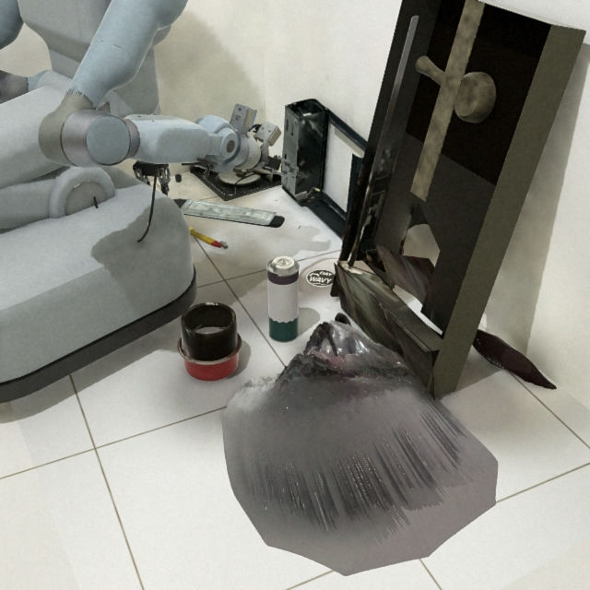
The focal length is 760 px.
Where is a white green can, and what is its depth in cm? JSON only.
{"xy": [289, 319], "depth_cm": 162.0}
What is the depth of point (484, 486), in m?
1.326
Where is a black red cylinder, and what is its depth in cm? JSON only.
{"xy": [201, 353], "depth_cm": 150.9}
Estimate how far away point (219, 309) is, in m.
1.583
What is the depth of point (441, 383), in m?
1.487
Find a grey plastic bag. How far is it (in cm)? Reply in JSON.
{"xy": [338, 423], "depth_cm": 138.2}
